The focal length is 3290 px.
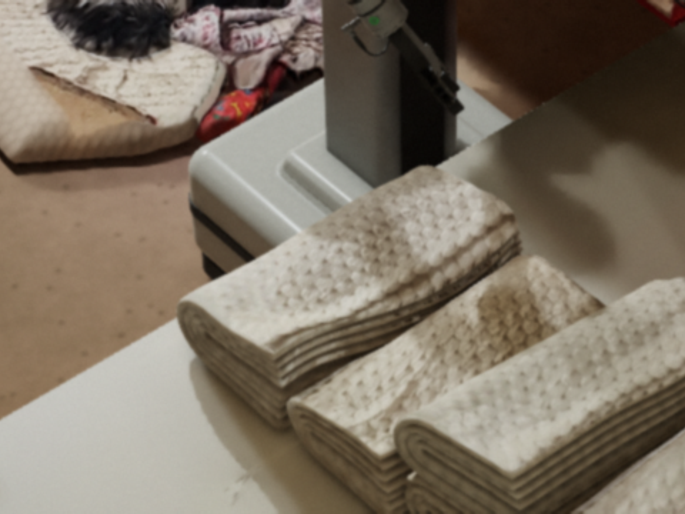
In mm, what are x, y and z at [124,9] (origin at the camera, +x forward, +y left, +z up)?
(6026, 399, 454)

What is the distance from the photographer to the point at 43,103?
5975 millimetres

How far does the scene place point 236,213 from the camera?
5.512 metres

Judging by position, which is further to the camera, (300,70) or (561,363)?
(300,70)

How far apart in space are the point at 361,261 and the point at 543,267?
242mm

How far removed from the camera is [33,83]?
6.011 metres

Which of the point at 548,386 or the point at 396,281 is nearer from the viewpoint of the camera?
the point at 548,386

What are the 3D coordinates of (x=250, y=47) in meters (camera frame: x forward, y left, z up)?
(6.025, 0.169, 0.383)

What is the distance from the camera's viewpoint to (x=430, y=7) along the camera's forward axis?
5.212 metres

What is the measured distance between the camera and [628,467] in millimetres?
4127

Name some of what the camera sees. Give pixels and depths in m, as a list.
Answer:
- cream dog bed (116, 107): 5.967 m

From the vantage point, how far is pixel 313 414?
4.225 meters

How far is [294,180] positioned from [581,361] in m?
1.444

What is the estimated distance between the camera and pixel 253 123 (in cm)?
561.6

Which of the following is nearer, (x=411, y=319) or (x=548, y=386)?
(x=548, y=386)

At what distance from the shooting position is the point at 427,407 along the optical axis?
4104mm

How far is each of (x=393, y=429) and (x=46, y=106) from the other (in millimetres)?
1946

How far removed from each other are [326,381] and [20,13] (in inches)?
80.42
